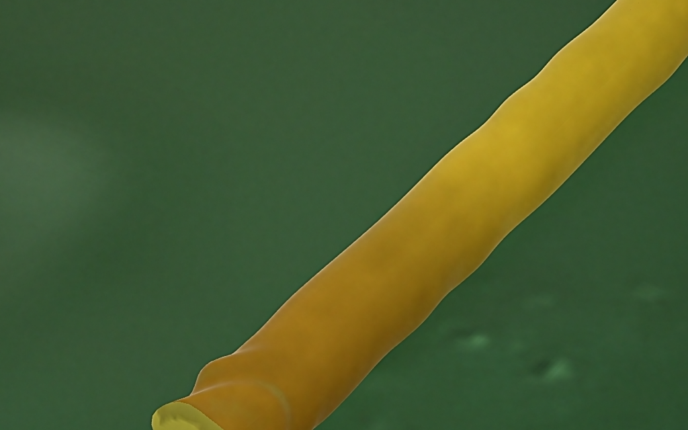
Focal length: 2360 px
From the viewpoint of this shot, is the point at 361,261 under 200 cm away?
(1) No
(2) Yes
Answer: (2) Yes
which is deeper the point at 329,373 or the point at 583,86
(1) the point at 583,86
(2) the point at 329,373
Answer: (1) the point at 583,86
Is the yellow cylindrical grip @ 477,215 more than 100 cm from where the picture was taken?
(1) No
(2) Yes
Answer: (1) No
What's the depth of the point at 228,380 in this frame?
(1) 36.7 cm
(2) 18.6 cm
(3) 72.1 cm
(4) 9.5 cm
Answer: (3) 72.1 cm
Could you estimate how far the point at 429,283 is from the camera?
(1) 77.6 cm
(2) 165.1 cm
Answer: (1) 77.6 cm
